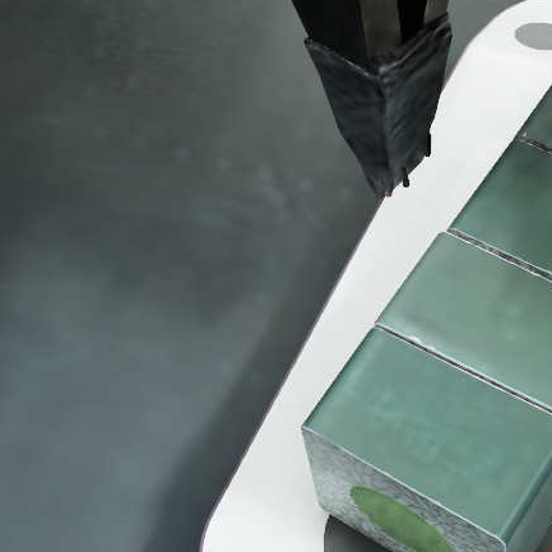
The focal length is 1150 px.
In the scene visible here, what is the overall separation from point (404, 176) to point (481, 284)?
0.02m

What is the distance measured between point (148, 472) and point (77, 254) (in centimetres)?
6.5

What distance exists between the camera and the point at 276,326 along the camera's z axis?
272 millimetres

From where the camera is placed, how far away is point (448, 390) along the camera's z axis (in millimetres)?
178

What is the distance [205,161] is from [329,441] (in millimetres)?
140

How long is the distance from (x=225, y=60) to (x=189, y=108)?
1.9cm

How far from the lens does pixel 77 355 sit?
0.28m

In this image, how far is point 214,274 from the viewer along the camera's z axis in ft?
0.93

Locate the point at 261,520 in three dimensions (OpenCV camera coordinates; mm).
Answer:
(-3, 45, 209)

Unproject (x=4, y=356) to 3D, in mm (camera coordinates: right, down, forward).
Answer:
(-66, 20, 277)

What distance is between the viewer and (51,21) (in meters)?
0.34

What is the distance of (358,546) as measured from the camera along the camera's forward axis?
0.20m

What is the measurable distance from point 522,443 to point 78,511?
117mm

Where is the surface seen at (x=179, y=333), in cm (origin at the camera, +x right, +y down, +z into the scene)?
(-2.3, 1.4, 27.4)

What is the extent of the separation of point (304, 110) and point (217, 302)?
0.06m

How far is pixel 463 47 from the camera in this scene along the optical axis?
31.2 centimetres

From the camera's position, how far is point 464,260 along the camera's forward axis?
192mm

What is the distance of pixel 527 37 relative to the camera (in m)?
0.27
